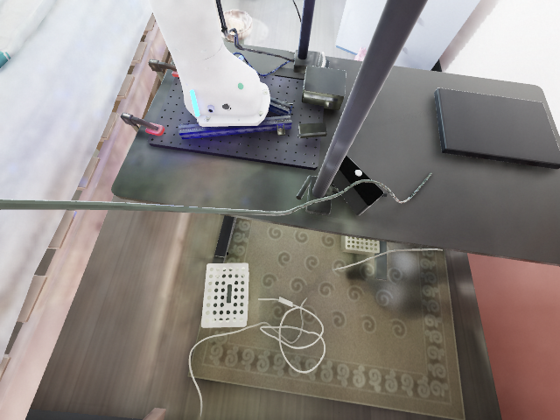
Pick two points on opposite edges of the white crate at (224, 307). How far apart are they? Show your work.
Physical size ≈ 22.5 cm
Opposite edges: (203, 295), (248, 296)
Apparent size = √((248 - 203)² + (296 - 295)²) = 45 px
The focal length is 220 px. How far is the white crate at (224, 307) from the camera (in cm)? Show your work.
Distance from the camera = focal length · physical size / apparent size = 220 · 22.5 / 45 = 110.0 cm
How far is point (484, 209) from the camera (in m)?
0.567
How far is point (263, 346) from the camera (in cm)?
120.2
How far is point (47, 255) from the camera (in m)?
1.337
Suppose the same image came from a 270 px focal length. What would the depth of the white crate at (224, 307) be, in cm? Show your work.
Distance from the camera = focal length · physical size / apparent size = 270 · 22.5 / 45 = 135.0 cm
